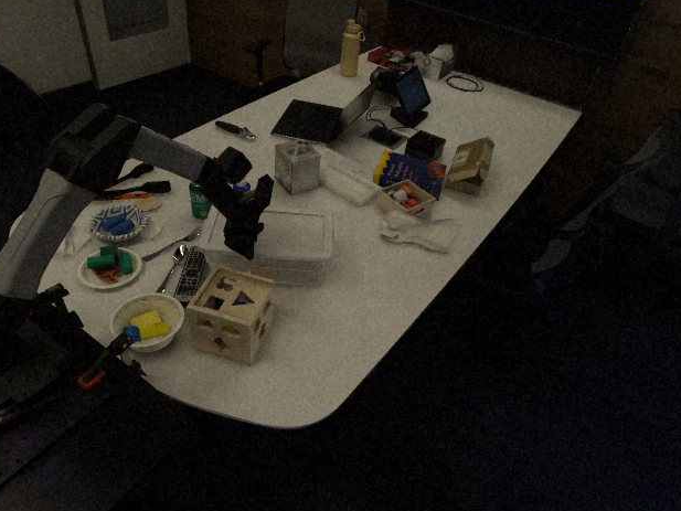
Q1. The small wooden box located at 423,198 nearer to the lens than the patterned paper bowl located at 141,221? True or false?
A1. False.

Q2. Which is the closer of the two, the brown cardboard box located at 475,160 or the wooden shape sorter cube located at 256,293?
A2. wooden shape sorter cube

Q3. From this vantage point, how far off is the point at 410,346? I need it in m. Leave out the unit.
A3. 2.1

Q4. What's the range from the camera to the point at 650,392? I need it in m. Leave out the unit.
A4. 2.1

Q5. What's the distance from my viewpoint to the point at 513,486? I need it in m. Leave out the unit.
A5. 1.7

Q6. I want to know how far the point at 167,341 is from the camera. I need it in m. Leave out the unit.
A6. 1.0

Q7. I'd like to know the distance between the patterned paper bowl located at 141,221 and the point at 334,187. I need it in m. Leave out the unit.
A7. 0.6

Q8. Depth-wise, the point at 334,187 or the point at 330,127: which comes first?
A8. point at 334,187

